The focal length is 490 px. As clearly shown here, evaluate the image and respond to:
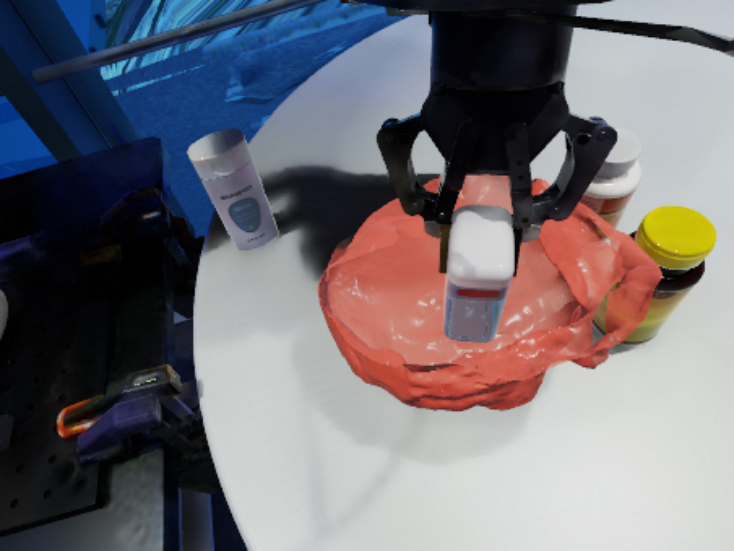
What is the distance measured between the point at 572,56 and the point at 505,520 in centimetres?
52.3

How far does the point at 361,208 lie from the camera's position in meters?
0.488

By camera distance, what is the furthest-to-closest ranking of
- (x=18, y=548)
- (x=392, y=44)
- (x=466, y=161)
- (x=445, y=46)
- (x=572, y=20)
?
1. (x=392, y=44)
2. (x=18, y=548)
3. (x=466, y=161)
4. (x=445, y=46)
5. (x=572, y=20)

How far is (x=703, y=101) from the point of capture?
20.77 inches

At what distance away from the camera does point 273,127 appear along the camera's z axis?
0.578 m

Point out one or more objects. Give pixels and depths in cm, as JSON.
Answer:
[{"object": "white bottle", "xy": [237, 207], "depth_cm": 42.3}, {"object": "small container", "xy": [486, 257], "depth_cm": 30.7}]

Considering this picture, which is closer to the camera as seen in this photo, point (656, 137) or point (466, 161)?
point (466, 161)

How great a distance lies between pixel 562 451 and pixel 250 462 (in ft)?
0.717

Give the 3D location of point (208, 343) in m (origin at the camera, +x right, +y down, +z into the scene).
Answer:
(-0.137, 0.059, 0.415)

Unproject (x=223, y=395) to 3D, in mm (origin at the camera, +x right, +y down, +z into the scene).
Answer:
(-115, 96, 386)

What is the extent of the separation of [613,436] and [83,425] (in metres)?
0.391

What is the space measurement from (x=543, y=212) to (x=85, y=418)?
0.363 m

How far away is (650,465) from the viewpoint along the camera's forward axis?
0.332m

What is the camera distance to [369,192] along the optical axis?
50.0cm

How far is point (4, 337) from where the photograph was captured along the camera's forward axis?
17.29 inches

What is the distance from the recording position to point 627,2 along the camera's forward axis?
0.650m

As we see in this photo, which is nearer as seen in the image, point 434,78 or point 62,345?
point 434,78

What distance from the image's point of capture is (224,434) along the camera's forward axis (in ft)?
1.207
